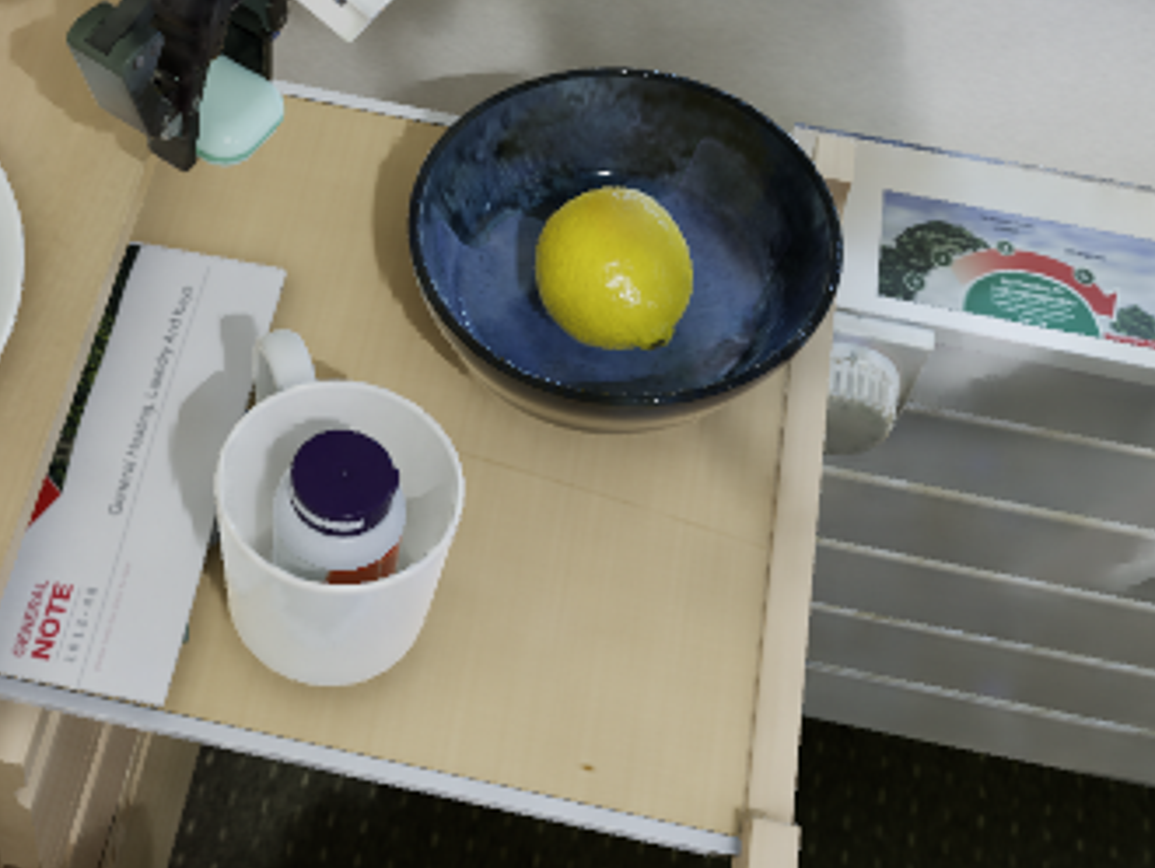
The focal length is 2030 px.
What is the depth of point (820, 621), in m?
1.289
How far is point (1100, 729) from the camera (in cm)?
132.3
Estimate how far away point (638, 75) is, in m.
0.921
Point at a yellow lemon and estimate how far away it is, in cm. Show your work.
Position in the image: (596, 299)
Edges: (614, 189), (614, 349)
Apparent size = 349 - 189 = 160 px
True size ≈ 6.9 cm
Distance from the camera = focal length * true size / apparent size = 2030 * 6.9 / 160 = 87.5 cm
